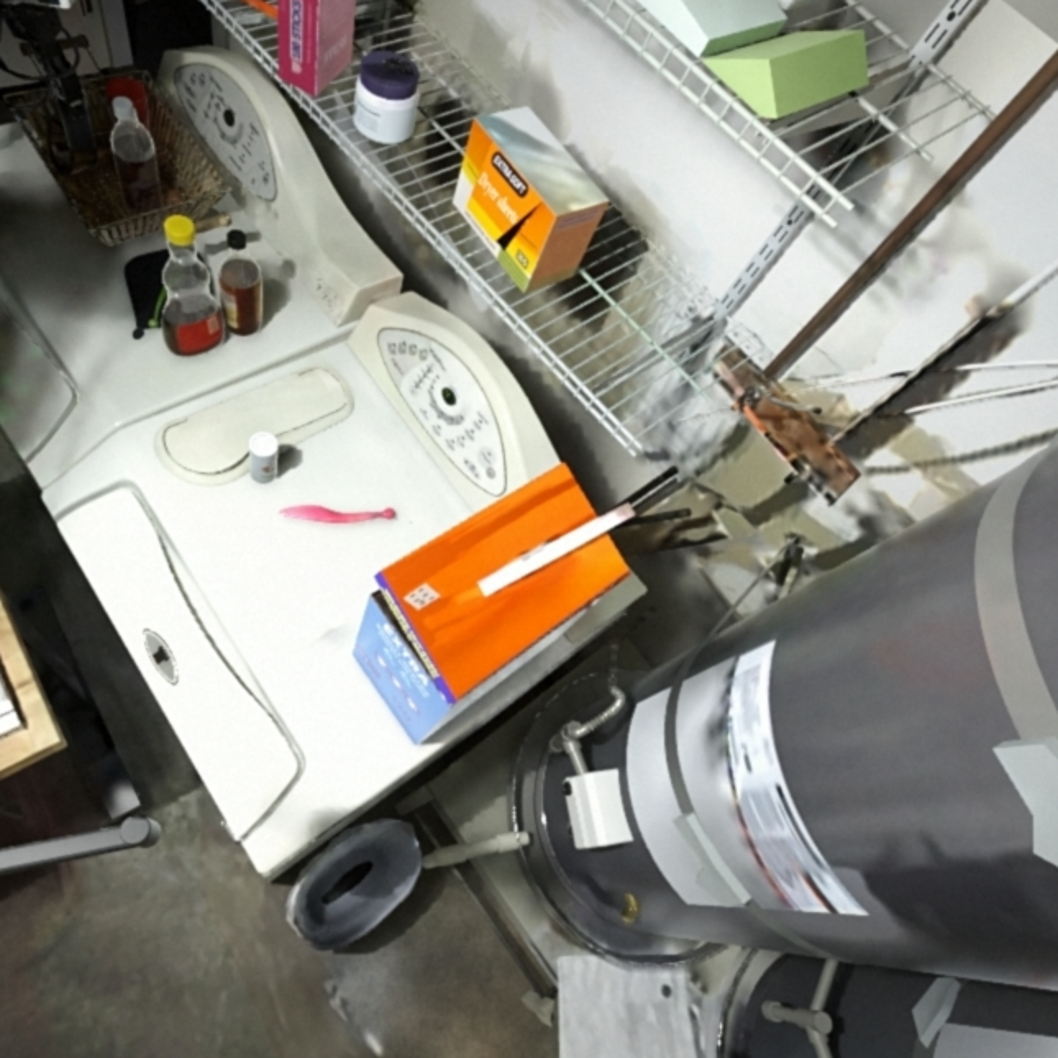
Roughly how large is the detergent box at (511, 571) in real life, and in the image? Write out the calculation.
Actual size ~ 38.4 cm
Endpoints: (369, 680), (592, 510)
Size in the image = sqrt((592 - 369)**2 + (680 - 510)**2) = 280 px
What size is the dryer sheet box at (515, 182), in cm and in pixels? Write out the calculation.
Actual size ~ 22.2 cm
Endpoints: (472, 127), (578, 262)
Size in the image = sqrt((578 - 472)**2 + (262 - 127)**2) = 172 px
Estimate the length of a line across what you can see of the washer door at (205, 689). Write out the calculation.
Actual size ~ 53.6 cm
Endpoints: (96, 500), (273, 808)
Size in the image = sqrt((273 - 96)**2 + (808 - 500)**2) = 355 px
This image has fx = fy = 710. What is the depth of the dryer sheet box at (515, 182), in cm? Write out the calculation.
Depth = focal length * actual size / size in the image = 710 * 22.2 / 172 = 91.6 cm
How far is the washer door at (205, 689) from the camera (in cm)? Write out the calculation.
Depth = focal length * actual size / size in the image = 710 * 53.6 / 355 = 107.2 cm
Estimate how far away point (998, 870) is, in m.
0.566
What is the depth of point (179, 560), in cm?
106.0
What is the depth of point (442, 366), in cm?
115.7
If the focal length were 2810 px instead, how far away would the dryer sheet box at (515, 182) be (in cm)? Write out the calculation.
Depth = focal length * actual size / size in the image = 2810 * 22.2 / 172 = 362.7 cm
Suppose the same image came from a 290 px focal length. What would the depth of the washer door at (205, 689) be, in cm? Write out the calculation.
Depth = focal length * actual size / size in the image = 290 * 53.6 / 355 = 43.8 cm
